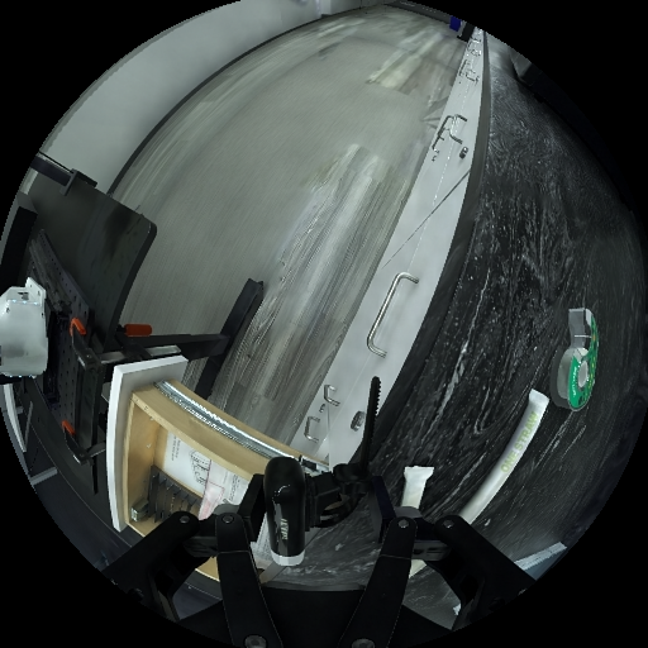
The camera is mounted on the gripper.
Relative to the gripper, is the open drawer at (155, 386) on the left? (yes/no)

Yes.

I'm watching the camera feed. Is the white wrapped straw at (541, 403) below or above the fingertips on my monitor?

The white wrapped straw at (541, 403) appears above the fingertips in the 2D image.

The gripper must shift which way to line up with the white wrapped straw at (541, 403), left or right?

Hmm, right.

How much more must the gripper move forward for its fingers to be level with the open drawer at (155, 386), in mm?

It's 147mm.

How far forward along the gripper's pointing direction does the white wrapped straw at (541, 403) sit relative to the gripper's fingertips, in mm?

13mm along the approach axis.

